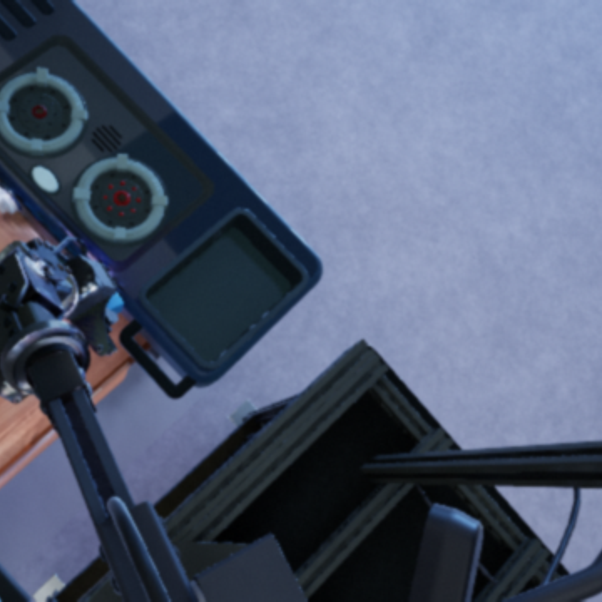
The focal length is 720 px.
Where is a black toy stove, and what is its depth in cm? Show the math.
Location: (184, 194)
Edge pixels: (26, 218), (161, 90)
Apparent span = √((161 - 26)² + (218 - 90)²) = 186 px
Actual span ≈ 18.3 cm
Depth = focal length × actual span / apparent span = 720 × 18.3 / 186 = 70.8 cm
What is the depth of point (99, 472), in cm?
34.3
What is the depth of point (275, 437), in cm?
69.7
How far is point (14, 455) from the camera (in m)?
0.64
